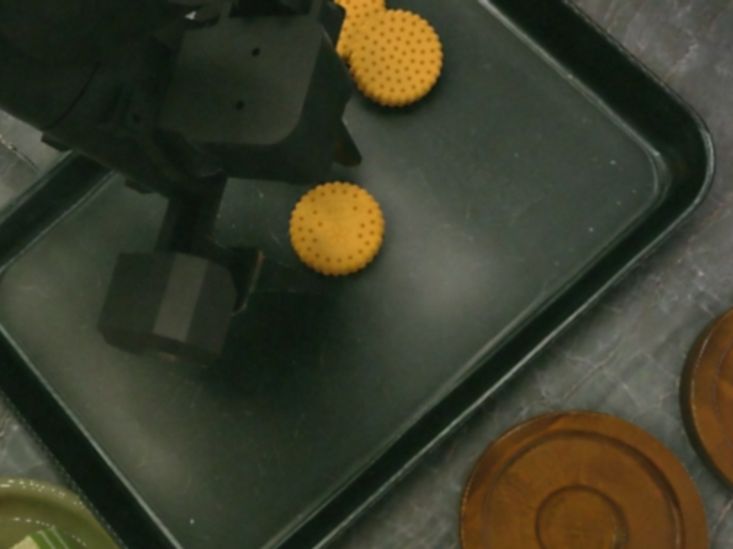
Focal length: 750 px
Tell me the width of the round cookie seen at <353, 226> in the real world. About 0.046 meters across.
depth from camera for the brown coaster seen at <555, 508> Its depth is about 0.354 meters.
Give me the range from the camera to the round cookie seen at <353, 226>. That's 0.381 meters.
